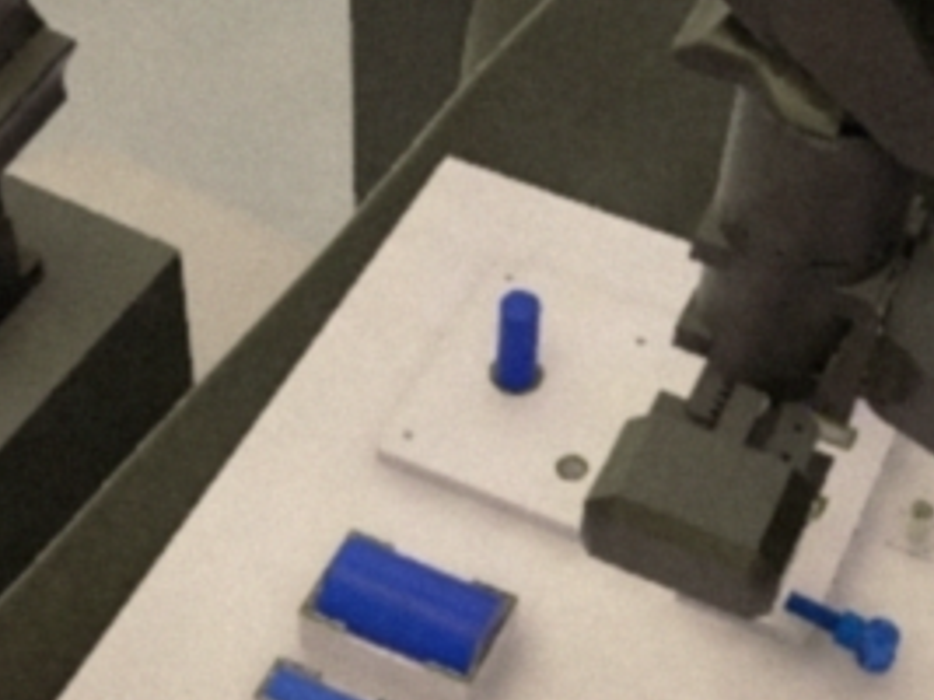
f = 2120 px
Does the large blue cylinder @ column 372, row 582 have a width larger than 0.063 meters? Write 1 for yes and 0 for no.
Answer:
0
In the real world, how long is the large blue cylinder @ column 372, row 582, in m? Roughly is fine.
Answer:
0.06 meters
